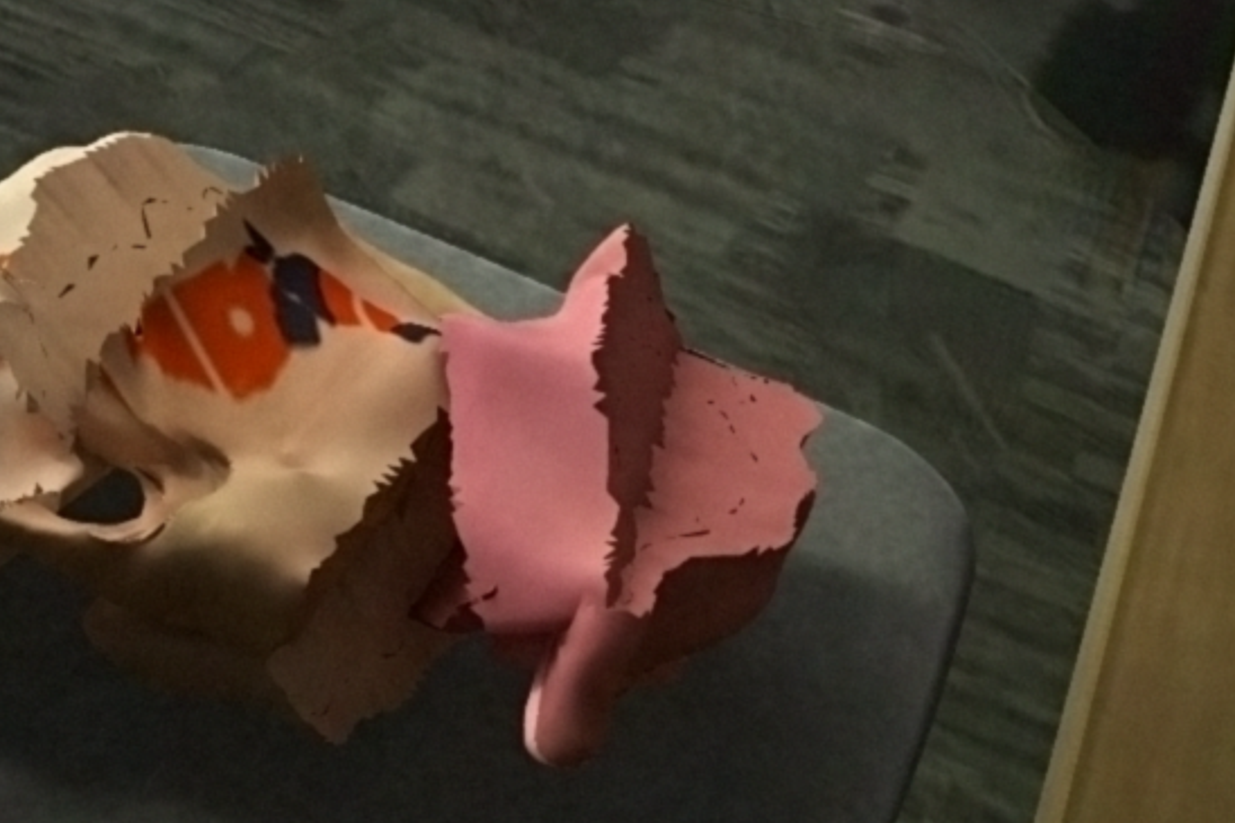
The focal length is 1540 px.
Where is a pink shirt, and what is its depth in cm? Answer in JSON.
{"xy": [571, 479], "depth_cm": 49.2}
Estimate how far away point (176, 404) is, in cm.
49.7
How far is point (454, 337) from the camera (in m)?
0.510
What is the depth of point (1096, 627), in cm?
51.2
